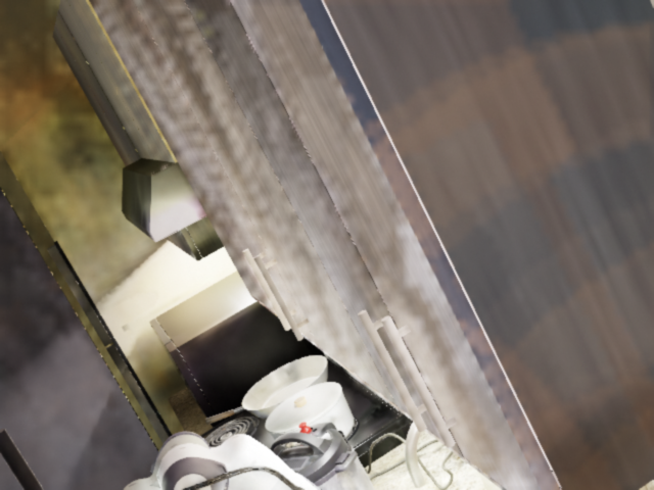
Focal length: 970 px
camera depth of point (486, 5): 91 centimetres
camera depth of point (107, 22): 221 centimetres
point (494, 286) z distance from camera: 94 centimetres
viewer distance to point (524, 16): 92 centimetres
